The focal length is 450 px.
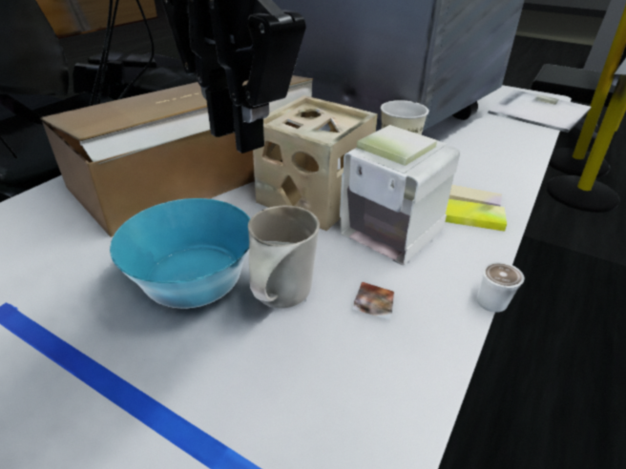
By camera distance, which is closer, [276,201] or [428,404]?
[428,404]

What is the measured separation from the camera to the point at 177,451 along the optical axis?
0.41 m

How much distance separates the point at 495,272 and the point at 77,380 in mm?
486

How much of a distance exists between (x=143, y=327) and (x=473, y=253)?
45.7 centimetres

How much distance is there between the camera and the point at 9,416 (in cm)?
43.1

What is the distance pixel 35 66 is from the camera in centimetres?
155.0

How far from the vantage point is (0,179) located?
1.18 meters

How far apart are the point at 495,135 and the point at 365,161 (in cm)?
55.4

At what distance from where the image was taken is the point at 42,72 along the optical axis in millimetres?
1576

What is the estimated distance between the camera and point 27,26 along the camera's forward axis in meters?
1.51

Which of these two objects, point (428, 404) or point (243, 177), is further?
point (243, 177)

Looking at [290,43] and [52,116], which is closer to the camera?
[290,43]

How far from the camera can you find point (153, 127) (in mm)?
635

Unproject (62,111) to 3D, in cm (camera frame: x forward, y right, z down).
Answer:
(156.1, -87.0, -42.9)

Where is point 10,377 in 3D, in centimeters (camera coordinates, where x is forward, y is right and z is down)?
(46.6, -31.4, 14.9)

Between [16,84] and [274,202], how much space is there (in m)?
1.34

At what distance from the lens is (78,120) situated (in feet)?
2.17
